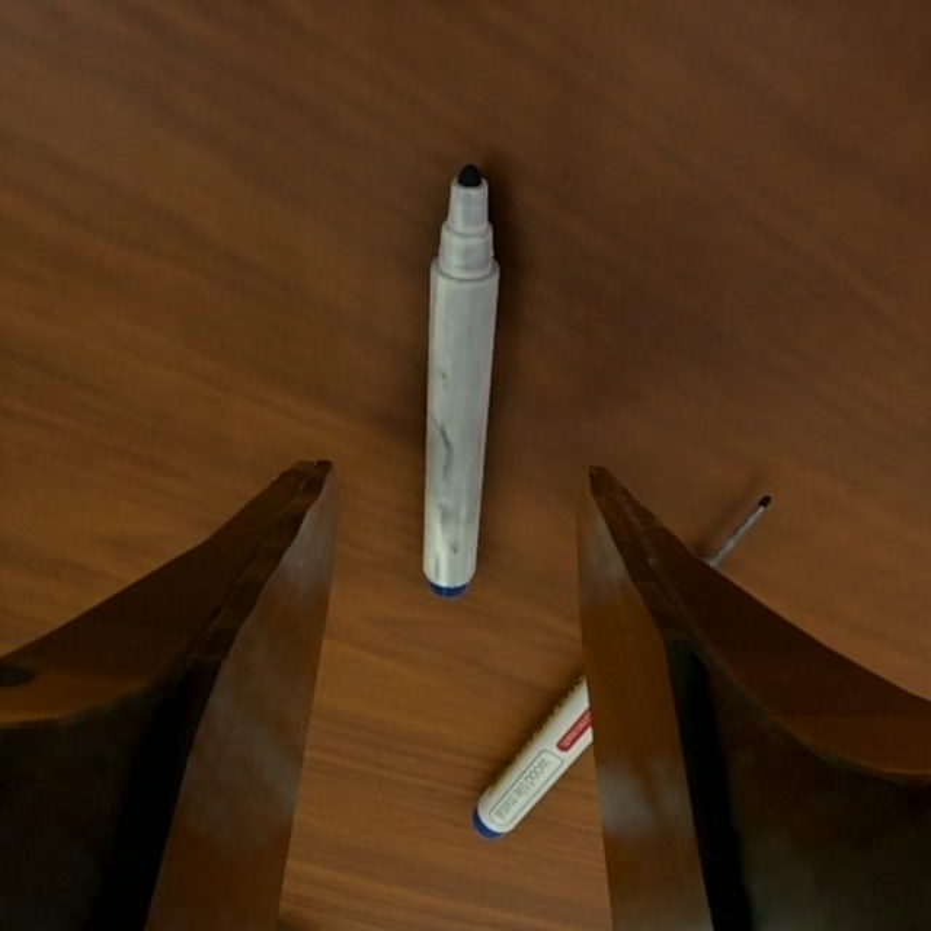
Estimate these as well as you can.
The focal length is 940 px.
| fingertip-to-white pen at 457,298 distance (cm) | 2.3 |
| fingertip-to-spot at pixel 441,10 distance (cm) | 6.0 |
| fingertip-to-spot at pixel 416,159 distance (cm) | 4.2 |
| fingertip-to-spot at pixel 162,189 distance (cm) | 5.6 |
